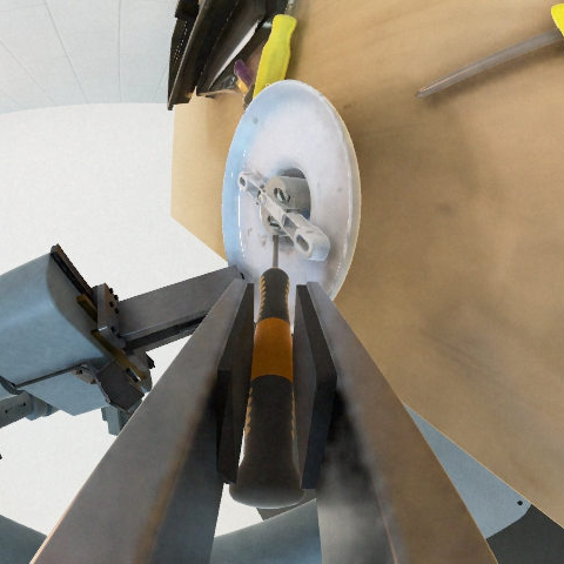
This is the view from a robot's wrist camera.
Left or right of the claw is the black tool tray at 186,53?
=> Left
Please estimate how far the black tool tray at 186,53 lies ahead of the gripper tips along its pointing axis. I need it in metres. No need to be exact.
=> About 0.23 m
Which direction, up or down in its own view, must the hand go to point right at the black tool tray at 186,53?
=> Up
